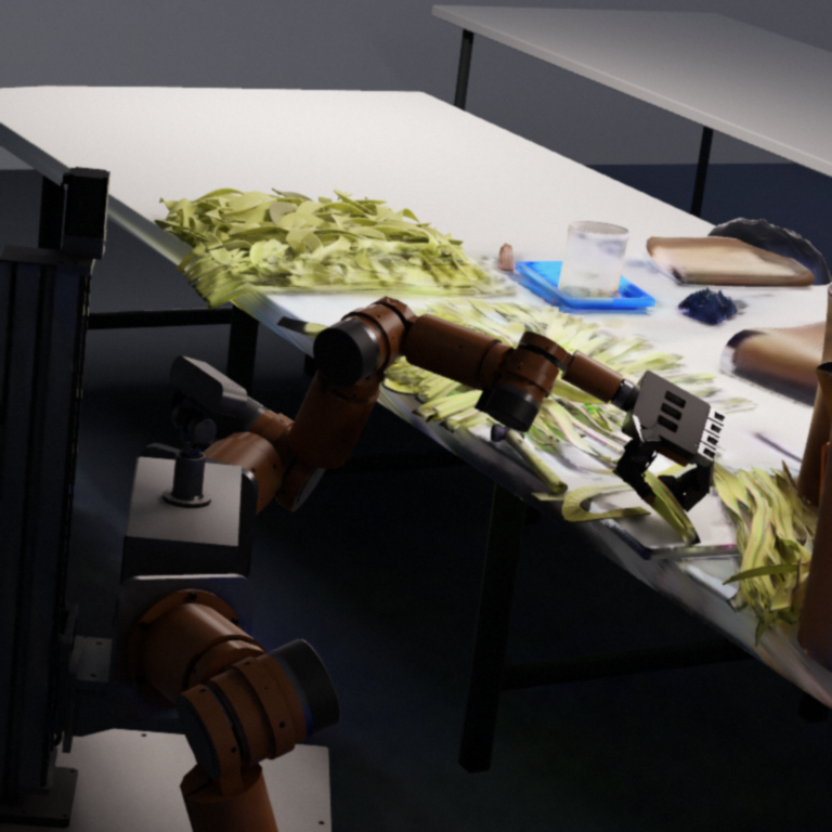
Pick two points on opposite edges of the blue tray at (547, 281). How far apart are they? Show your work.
True span ≈ 29.7 cm
Edges: (522, 274), (654, 305)
Span in the image = √((654 - 522)² + (305 - 274)²) = 136 px
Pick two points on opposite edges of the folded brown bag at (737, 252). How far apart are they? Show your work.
True span ≈ 39.3 cm
Edges: (647, 252), (818, 252)
Span in the image = 818 - 647 = 171 px
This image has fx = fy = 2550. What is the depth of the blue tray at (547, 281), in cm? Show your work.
Distance from the camera = focal length · true span / span in the image = 2550 · 29.7 / 136 = 556.9 cm
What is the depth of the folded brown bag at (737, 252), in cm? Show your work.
Distance from the camera = focal length · true span / span in the image = 2550 · 39.3 / 171 = 586.1 cm
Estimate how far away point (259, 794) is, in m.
3.262
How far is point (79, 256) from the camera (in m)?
3.560
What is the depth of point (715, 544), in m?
3.961
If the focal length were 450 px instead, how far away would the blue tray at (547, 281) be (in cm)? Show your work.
Distance from the camera = focal length · true span / span in the image = 450 · 29.7 / 136 = 98.3 cm
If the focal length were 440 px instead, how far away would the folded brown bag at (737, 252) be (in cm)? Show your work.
Distance from the camera = focal length · true span / span in the image = 440 · 39.3 / 171 = 101.1 cm
